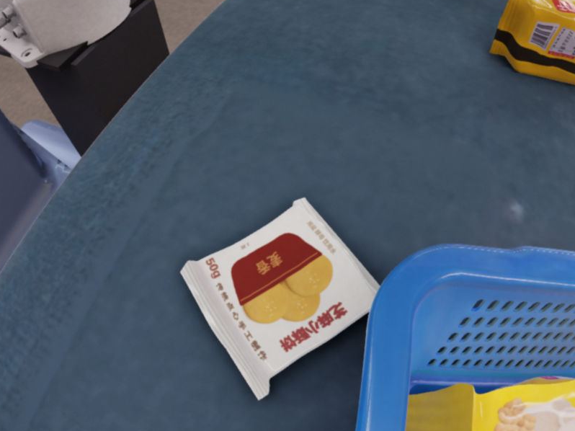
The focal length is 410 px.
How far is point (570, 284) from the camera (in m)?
0.137
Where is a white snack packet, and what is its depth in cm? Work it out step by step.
Position in the image: (312, 290)
Edges: (216, 335), (347, 248)
Size in pixels = √((347 - 216)² + (335 - 248)²) = 157 px
Real size ≈ 9.3 cm
Depth = focal length · real size / size in pixels = 410 · 9.3 / 157 = 24.3 cm
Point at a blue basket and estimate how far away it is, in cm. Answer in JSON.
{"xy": [429, 295], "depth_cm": 15.0}
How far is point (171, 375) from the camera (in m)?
0.237
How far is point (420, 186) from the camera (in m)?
0.286
